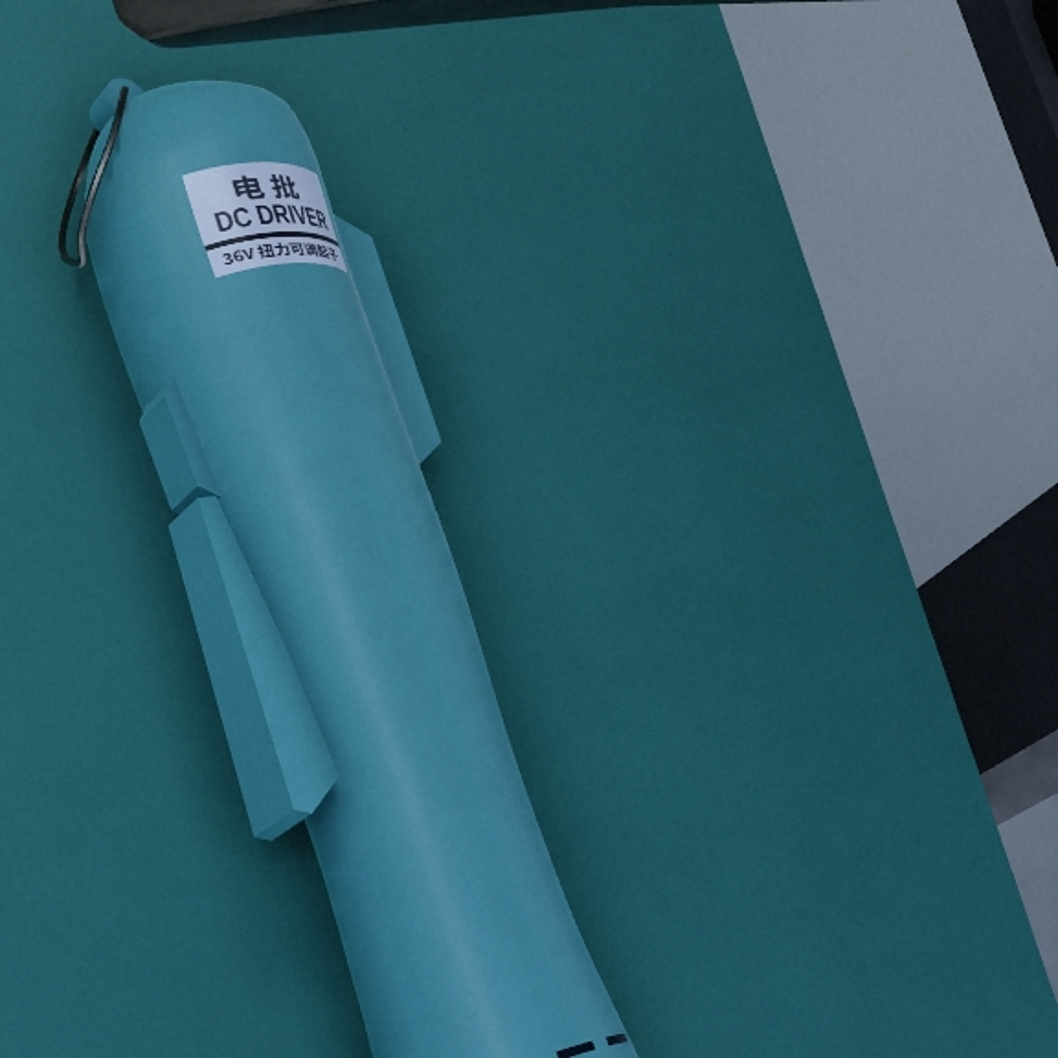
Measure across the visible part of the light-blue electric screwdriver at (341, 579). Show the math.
Actual size ≈ 3.7 cm
Edges: (196, 628), (447, 544)
Size in pixels = √((447 − 196)² + (628 − 544)²) = 265 px
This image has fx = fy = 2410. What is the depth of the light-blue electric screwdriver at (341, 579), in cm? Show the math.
Distance = focal length × actual size / size in pixels = 2410 × 3.7 / 265 = 33.6 cm
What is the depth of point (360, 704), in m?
0.324
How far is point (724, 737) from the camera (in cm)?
37.3
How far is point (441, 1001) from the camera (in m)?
0.312
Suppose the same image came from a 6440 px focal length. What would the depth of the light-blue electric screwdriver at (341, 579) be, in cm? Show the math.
Distance = focal length × actual size / size in pixels = 6440 × 3.7 / 265 = 89.9 cm
